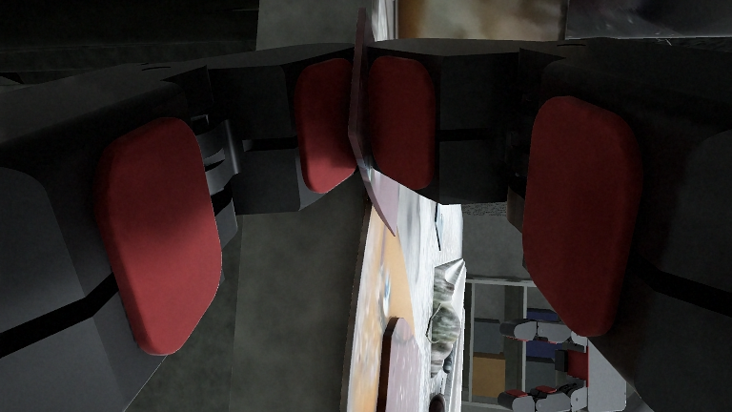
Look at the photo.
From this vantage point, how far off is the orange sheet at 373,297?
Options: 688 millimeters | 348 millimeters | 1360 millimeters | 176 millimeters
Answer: 176 millimeters
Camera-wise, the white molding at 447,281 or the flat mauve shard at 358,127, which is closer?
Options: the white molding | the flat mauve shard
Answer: the flat mauve shard
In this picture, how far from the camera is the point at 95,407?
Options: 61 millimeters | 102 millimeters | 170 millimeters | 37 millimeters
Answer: 61 millimeters
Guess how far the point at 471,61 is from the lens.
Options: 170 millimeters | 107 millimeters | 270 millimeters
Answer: 107 millimeters
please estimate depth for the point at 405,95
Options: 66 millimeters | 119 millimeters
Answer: 119 millimeters
